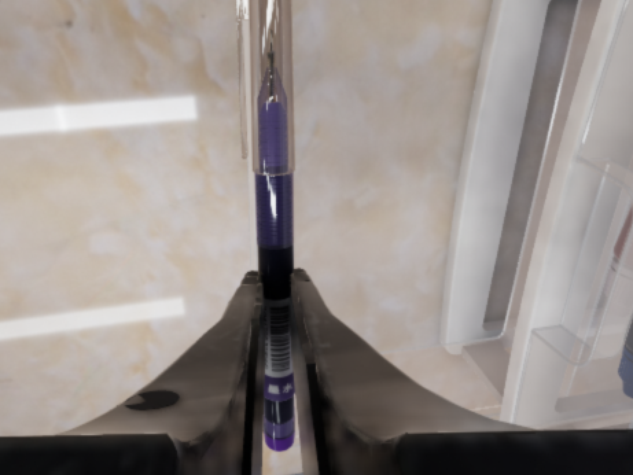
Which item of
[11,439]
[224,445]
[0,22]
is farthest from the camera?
[0,22]

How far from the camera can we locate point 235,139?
231mm

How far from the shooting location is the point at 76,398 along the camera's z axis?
280 mm

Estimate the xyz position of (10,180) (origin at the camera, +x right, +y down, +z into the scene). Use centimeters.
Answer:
(-14.6, -2.7, 21.2)

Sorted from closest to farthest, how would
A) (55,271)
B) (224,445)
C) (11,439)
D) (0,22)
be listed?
(11,439), (224,445), (0,22), (55,271)

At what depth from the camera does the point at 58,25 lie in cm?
18.8

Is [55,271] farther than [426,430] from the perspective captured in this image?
Yes

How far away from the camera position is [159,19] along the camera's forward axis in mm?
197

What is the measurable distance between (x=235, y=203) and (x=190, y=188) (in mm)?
25

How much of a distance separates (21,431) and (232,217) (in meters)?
0.188

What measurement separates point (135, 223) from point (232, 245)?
0.053 metres

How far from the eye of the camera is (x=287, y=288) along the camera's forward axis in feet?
0.459

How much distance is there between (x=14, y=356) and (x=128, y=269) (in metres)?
0.084

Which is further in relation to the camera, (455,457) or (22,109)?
(22,109)

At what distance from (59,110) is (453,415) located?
0.695ft

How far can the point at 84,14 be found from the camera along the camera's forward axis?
18.9 centimetres

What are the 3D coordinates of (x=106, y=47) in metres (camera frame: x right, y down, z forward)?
(-0.093, -0.084, 0.197)

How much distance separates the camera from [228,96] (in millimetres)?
220

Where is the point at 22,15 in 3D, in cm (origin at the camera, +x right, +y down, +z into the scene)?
(-12.4, -9.3, 18.3)

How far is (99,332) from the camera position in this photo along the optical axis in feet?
0.862

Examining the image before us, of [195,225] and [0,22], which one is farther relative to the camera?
[195,225]

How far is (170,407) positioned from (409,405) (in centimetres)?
3.2

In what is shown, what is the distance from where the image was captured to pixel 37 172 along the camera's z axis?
214mm
